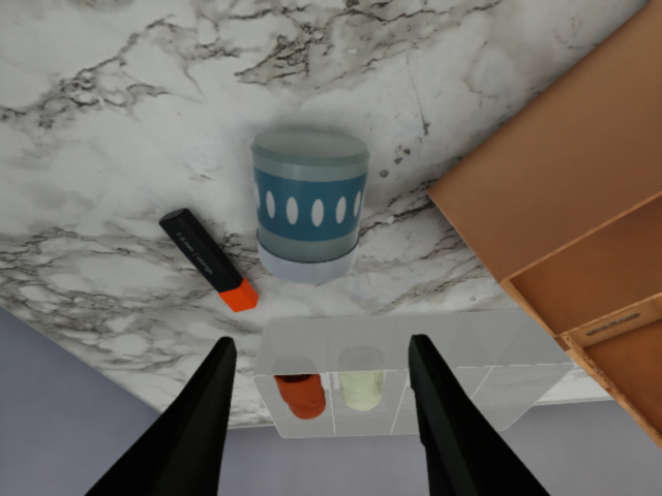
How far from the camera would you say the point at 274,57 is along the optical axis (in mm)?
128

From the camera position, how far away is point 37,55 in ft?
0.412

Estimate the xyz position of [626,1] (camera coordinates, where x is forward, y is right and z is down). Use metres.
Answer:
(0.117, 0.140, -0.117)

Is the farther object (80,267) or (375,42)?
(80,267)

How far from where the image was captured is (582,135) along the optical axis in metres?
0.106

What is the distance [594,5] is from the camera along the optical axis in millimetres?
118

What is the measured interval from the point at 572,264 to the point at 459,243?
74 mm

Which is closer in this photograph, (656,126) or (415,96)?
(656,126)

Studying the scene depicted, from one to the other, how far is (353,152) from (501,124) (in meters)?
0.104

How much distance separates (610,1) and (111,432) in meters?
0.640

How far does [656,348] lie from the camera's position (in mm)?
257

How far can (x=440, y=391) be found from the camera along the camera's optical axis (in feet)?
0.266

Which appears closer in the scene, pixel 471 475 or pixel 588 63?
pixel 471 475

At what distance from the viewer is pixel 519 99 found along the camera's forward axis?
0.141 m

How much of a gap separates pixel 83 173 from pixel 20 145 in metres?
0.033

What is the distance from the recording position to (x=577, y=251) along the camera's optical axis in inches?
5.36

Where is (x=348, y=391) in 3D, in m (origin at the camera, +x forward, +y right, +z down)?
(0.294, 0.020, 0.170)
